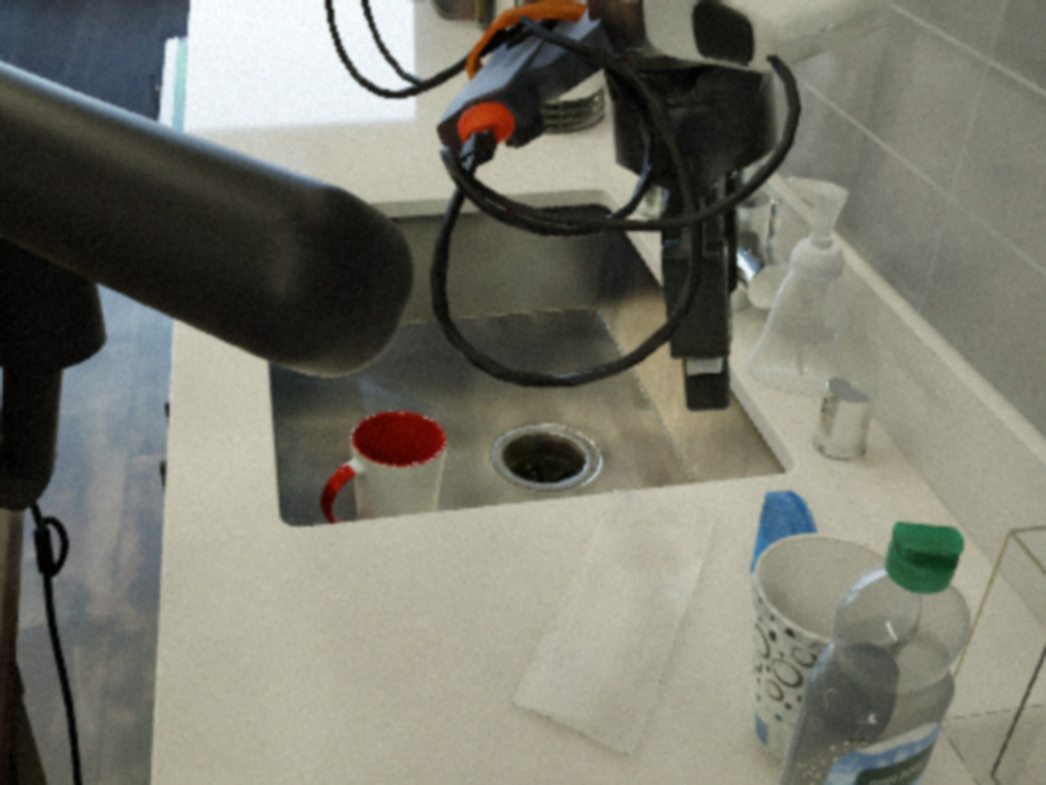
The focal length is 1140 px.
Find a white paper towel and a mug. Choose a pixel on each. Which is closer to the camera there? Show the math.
White paper towel: at (630, 543), depth ≈ 83.2 cm
Mug: at (397, 440), depth ≈ 108.7 cm
Comparison: 83.2 < 108.7
Closer: white paper towel
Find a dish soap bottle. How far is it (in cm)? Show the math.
Pixel: (845, 728)
Edge pixels: (803, 687), (942, 724)
Apparent size = √((942 - 803)² + (724 - 687)²) = 144 px
Actual size ≈ 6.7 cm
Distance = focal length × actual size / apparent size = 1140 × 6.7 / 144 = 53.0 cm
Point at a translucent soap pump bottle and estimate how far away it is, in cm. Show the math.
Pixel: (802, 321)
Edge pixels: (764, 327), (837, 341)
Apparent size = √((837 - 764)² + (341 - 327)²) = 74 px
Actual size ≈ 6.2 cm
Distance = focal length × actual size / apparent size = 1140 × 6.2 / 74 = 95.5 cm
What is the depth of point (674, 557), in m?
0.821
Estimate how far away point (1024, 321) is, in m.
0.786
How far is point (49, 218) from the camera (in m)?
0.194
